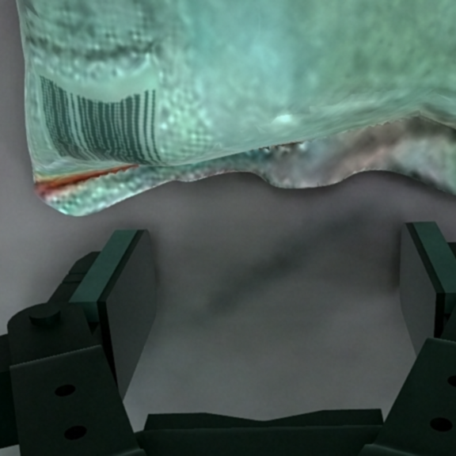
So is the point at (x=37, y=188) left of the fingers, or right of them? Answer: left
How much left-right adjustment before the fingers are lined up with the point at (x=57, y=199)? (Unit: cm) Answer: left 5.0
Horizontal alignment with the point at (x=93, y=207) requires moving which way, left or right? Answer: left
